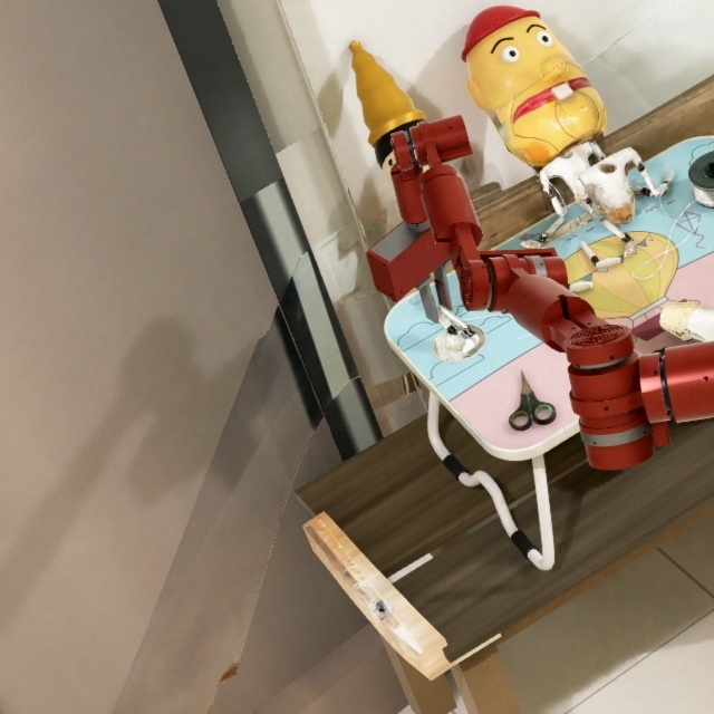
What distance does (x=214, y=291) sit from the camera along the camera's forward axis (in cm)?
298.3

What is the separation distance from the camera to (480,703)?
3.038 meters

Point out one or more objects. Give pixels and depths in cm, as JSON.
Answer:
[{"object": "yellow mask", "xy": [527, 79], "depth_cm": 310.8}, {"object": "scissors", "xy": [523, 409], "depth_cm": 282.2}]

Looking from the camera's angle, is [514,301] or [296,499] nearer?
[514,301]

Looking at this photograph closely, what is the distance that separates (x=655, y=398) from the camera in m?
2.250

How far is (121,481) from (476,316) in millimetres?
564

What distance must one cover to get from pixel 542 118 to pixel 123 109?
68.0cm

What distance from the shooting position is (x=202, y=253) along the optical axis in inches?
115.79

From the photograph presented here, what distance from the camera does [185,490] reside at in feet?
10.200

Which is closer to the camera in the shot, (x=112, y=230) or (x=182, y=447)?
(x=112, y=230)

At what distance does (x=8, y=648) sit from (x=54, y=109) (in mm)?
820

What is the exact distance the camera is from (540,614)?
3016 millimetres

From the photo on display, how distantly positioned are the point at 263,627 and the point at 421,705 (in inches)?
12.25

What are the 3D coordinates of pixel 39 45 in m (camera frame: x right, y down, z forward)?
(-0.400, -0.393, 2.651)

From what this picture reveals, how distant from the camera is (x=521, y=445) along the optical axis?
2.786 metres

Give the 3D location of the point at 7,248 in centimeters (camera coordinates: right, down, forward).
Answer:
(-45.7, -14.2, 275.0)

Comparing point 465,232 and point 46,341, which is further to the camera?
point 46,341

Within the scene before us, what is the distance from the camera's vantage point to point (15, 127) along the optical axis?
2680 mm
